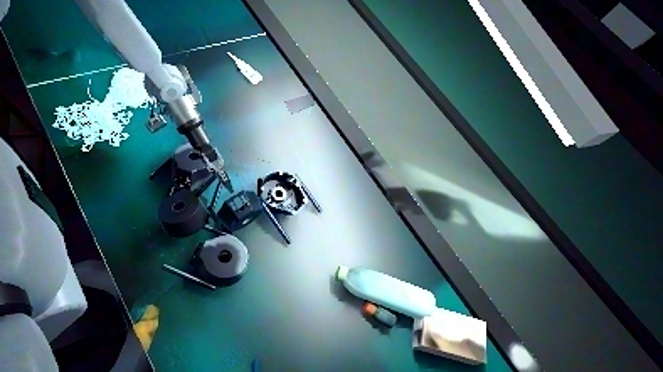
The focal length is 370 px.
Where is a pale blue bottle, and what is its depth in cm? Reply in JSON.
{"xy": [389, 295], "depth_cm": 99.8}
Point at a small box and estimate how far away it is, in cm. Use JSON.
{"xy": [453, 342], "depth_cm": 99.8}
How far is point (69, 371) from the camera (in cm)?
115.1
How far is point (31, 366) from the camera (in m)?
0.391
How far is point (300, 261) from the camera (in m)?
1.055
